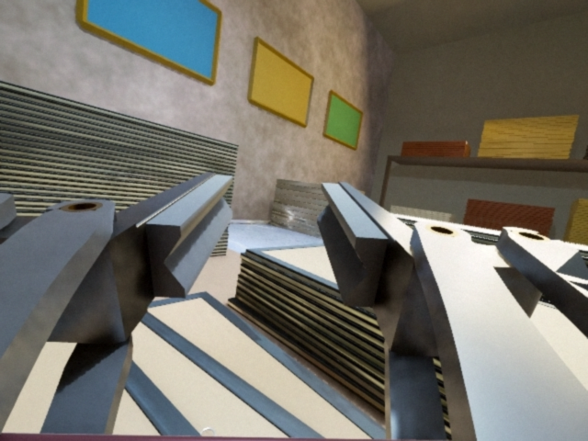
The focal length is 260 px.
pixel (25, 192) camera range:
50 centimetres
pixel (150, 428) distance from viewpoint:
19 centimetres
closest between pixel (91, 240) and pixel (216, 231):
pixel (91, 240)
pixel (350, 322) distance from lens:
34 centimetres
Euclidean distance pixel (25, 192) to pixel (31, 254):
68 centimetres
distance from camera to pixel (238, 359):
31 centimetres
